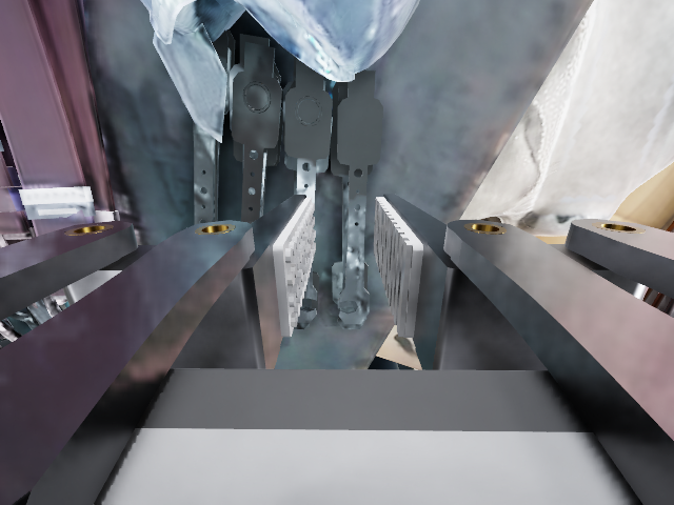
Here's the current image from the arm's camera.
depth order the surface at (285, 135) vs the surface at (296, 28) - farther:
The surface at (285, 135).
Euclidean the surface at (281, 438)–the tag at (260, 40):
191 millimetres.
nearer the camera, the surface at (358, 219) or the flat grey strip at (249, 115):
The flat grey strip at (249, 115).
closest between the surface at (28, 369) and the flat grey plate at (345, 174):
The surface at (28, 369).
